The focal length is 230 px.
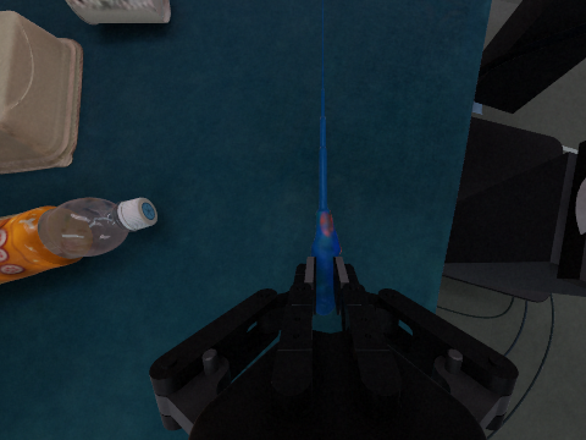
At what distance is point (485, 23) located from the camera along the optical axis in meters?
0.29

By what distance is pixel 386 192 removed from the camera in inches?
10.17

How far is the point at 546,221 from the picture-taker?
0.806ft

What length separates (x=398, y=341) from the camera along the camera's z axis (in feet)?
0.36

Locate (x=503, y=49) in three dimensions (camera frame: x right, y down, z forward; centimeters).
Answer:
(49.8, -40.0, 49.4)

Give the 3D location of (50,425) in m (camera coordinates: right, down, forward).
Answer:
(-0.228, 0.197, 0.251)

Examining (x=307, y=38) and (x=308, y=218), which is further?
(x=307, y=38)

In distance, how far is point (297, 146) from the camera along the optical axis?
281 millimetres

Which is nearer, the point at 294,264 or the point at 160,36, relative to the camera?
the point at 294,264

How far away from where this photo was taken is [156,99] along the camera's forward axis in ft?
1.02

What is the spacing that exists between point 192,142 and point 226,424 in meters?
0.29

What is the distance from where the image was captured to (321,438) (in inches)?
2.41

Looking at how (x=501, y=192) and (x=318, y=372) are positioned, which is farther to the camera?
(x=501, y=192)

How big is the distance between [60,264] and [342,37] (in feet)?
1.34

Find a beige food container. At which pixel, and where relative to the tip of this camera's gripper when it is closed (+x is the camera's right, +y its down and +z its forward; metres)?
[20,84], offset (-0.306, -0.179, 0.114)

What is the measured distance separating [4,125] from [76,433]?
30.8cm

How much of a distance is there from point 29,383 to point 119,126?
0.28 meters

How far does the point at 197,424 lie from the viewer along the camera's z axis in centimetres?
6.9
